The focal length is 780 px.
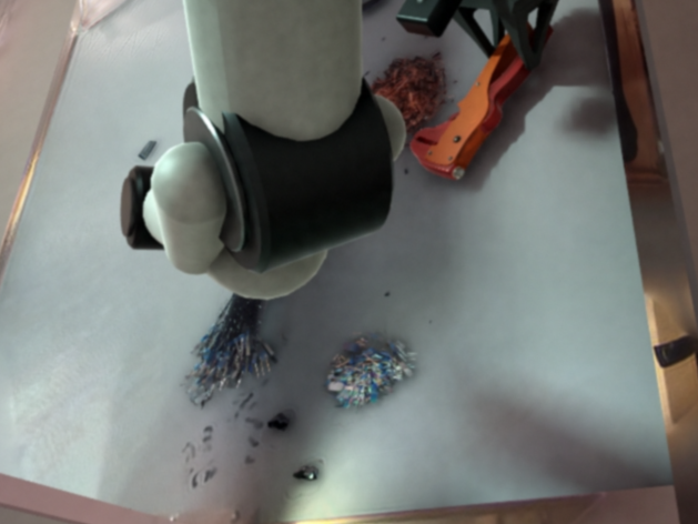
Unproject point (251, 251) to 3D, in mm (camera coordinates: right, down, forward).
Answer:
(-41, -4, 327)

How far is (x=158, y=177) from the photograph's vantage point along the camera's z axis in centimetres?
31.7

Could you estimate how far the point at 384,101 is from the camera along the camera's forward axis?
0.35 metres

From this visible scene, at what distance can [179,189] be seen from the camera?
312mm

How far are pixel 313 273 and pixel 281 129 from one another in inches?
4.72

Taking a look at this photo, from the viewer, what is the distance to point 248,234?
0.32 metres

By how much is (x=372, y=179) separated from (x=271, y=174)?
0.04 meters

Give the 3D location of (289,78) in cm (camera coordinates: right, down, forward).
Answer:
(-2.2, -6.7, 28.5)

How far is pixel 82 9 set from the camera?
1.40 m

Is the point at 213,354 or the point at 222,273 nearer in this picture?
the point at 222,273

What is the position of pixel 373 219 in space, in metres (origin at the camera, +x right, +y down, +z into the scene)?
(0.010, -0.018, 0.334)

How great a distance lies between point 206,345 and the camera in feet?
2.79

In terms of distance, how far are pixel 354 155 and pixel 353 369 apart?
17.00 inches

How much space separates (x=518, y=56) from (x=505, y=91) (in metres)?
0.04

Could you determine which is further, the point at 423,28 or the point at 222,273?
the point at 423,28

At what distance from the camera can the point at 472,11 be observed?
72.4 centimetres

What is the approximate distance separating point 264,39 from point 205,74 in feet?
0.11

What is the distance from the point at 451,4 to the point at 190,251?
38.3 centimetres

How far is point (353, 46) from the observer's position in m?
0.30

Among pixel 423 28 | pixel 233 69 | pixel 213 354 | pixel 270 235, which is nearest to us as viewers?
pixel 233 69

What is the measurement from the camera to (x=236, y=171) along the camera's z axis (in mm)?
304

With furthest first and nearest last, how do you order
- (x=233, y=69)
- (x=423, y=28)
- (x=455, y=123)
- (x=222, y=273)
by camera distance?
(x=455, y=123) → (x=423, y=28) → (x=222, y=273) → (x=233, y=69)

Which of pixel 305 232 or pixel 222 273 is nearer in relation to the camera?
pixel 305 232
